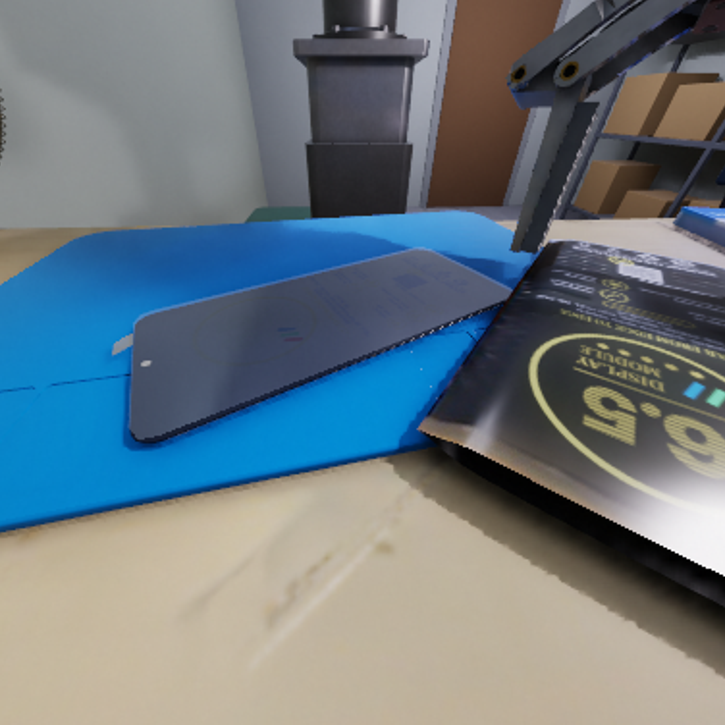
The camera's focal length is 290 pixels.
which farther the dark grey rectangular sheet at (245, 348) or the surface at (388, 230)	surface at (388, 230)
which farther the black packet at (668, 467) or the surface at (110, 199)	surface at (110, 199)
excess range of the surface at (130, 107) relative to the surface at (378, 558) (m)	0.849
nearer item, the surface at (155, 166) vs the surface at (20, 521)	surface at (20, 521)
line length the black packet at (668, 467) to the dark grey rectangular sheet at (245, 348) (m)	0.112
